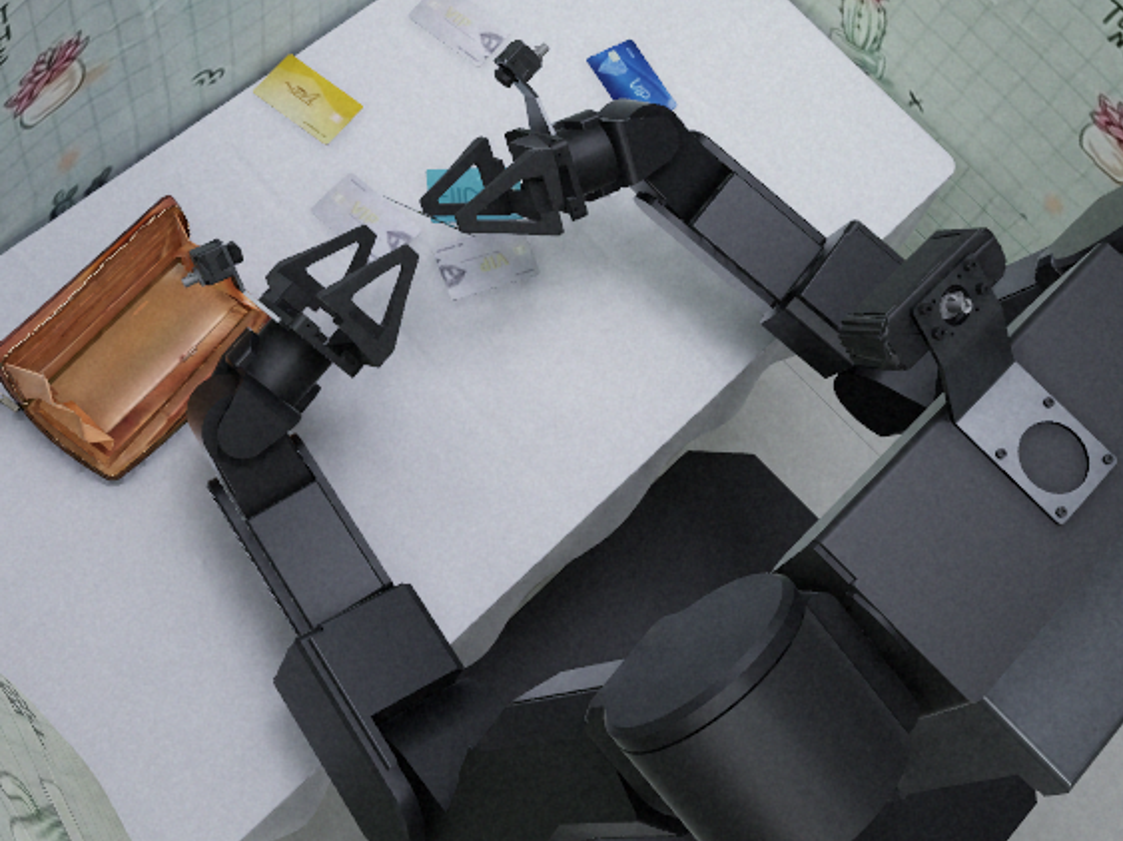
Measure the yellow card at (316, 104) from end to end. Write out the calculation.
Actual size ≈ 8.5 cm
Edges: (271, 72), (344, 125)
Apparent size = √((344 − 271)² + (125 − 72)²) = 90 px
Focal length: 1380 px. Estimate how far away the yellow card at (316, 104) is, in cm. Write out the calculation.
Distance from the camera = focal length × actual size ÷ apparent size = 1380 × 8.5 ÷ 90 = 130.3 cm
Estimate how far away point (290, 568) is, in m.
1.01
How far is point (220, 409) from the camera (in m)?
1.01
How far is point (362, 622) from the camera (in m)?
0.99
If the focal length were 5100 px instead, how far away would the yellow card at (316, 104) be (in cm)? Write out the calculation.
Distance from the camera = focal length × actual size ÷ apparent size = 5100 × 8.5 ÷ 90 = 481.7 cm
